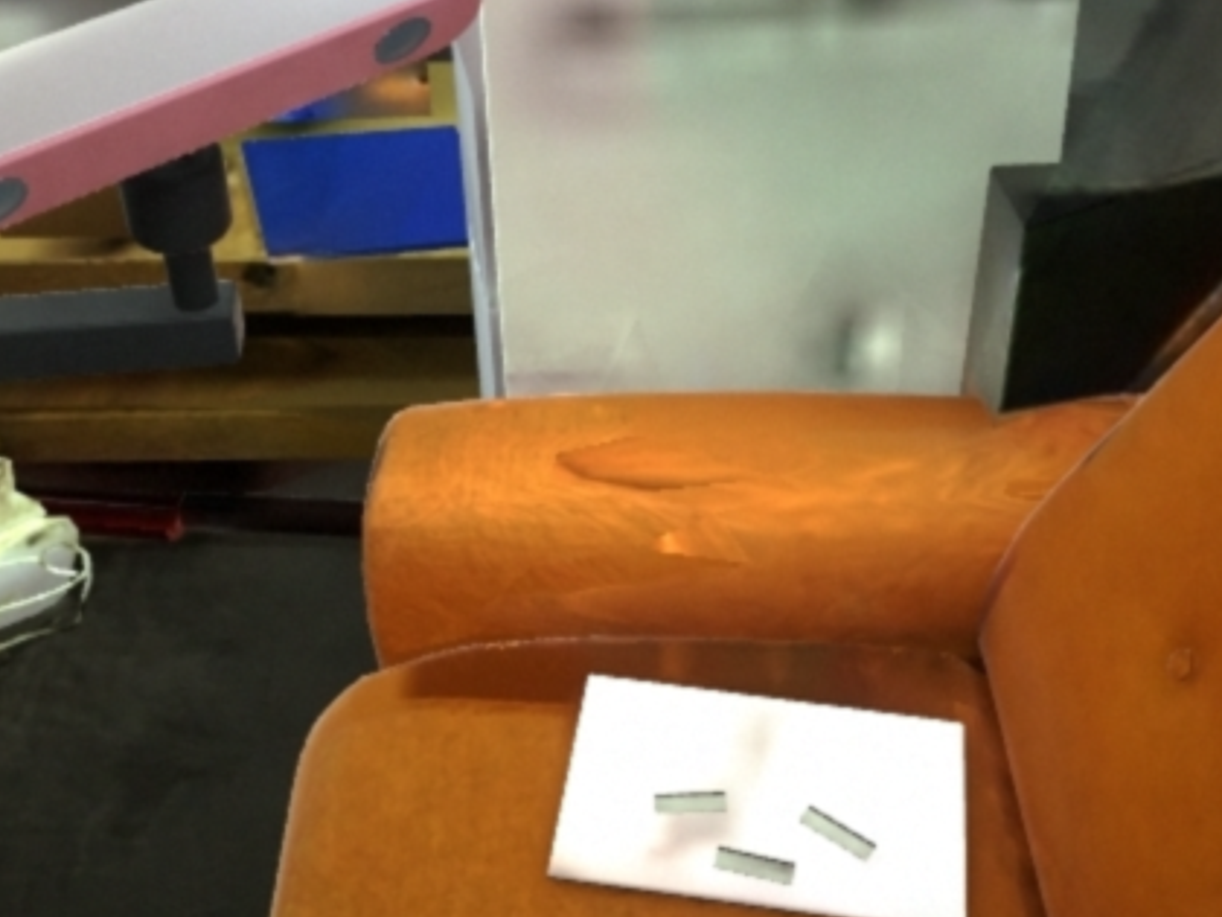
Please estimate the real-world length of the white rectangular panel at (679, 743), taking its longest visible dimension. (in m) Roughly is fine. Leave out the unit.
0.3
